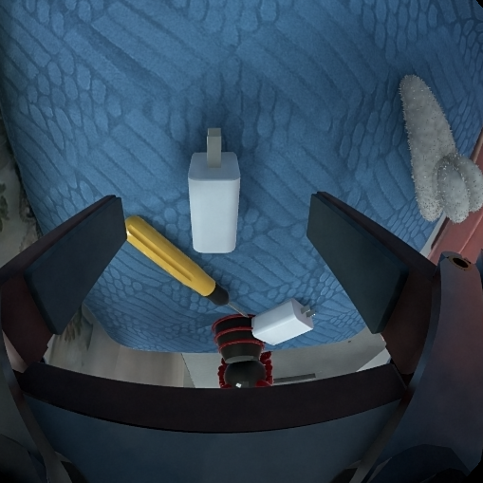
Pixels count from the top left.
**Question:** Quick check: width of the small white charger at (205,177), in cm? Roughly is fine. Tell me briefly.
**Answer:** Approximately 2 cm.

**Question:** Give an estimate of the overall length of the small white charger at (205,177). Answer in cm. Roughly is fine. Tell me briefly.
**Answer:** About 7 cm, I think.

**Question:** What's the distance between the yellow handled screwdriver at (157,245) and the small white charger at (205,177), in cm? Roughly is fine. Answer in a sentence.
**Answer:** I'd say 7 cm.

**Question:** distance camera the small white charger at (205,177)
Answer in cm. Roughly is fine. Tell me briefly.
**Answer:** Around 10 cm.

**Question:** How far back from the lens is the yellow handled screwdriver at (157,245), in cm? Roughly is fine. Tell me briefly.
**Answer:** Close to 16 cm.

